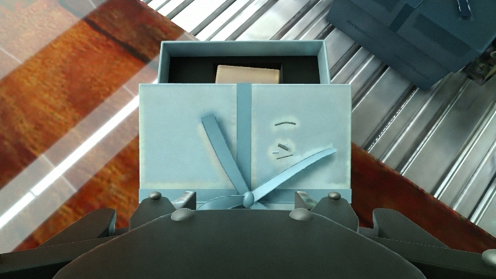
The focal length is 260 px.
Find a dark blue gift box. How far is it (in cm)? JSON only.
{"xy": [346, 19], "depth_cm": 30.3}
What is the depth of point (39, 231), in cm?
25.1
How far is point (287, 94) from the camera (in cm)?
18.2
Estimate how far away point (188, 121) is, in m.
0.182
